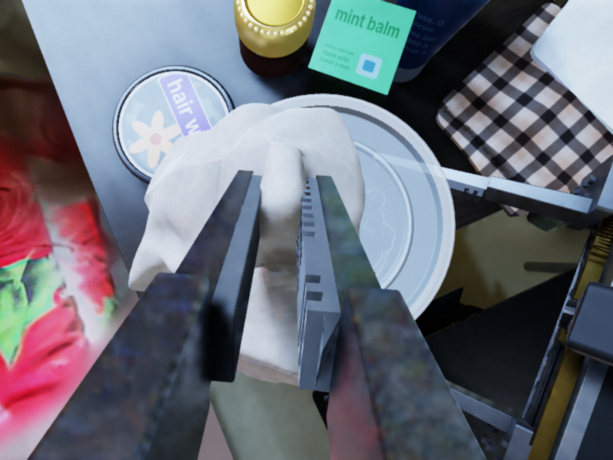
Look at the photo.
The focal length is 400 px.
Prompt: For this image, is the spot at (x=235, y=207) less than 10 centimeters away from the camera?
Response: yep

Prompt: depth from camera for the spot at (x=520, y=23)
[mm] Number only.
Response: 317

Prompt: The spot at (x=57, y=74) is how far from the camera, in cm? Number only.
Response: 28.9

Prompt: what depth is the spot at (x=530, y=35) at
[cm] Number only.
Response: 30.0

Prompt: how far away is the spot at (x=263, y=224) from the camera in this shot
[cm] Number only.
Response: 8.2

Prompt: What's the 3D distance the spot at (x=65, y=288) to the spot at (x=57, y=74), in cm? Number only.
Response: 32.6

